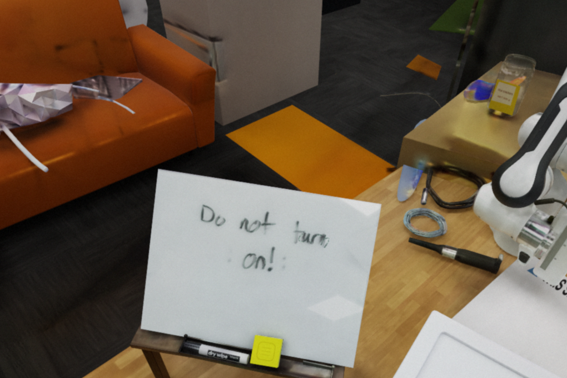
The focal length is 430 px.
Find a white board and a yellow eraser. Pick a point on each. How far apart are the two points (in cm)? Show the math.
White board: at (247, 260), depth ≈ 77.8 cm
Yellow eraser: at (269, 356), depth ≈ 76.5 cm
Difference across the image ≈ 17.2 cm
Depth difference = 77.8 − 76.5 = 1.3 cm
Distance = √(difference across the image² + depth difference²) = √(17.2² + 1.3²) = 17.2 cm
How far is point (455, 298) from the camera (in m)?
1.159
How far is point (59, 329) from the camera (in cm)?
183.3
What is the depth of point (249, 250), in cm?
77.6
